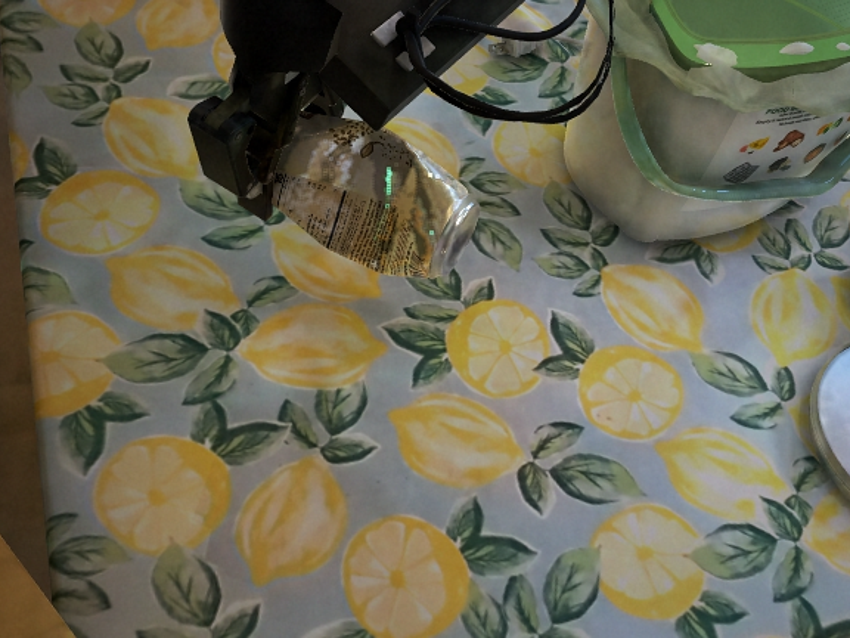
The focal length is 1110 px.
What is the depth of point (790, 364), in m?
0.809
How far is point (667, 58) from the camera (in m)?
0.674
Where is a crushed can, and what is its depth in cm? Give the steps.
Position in the image: (354, 179)
Endpoints: (346, 258), (402, 137)
Size in the image = √((402 − 346)² + (258 − 137)²) = 133 px
Actual size ≈ 8.3 cm
Distance = focal length × actual size ÷ size in the image = 1110 × 8.3 ÷ 133 = 69.3 cm
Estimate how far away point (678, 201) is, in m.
0.803
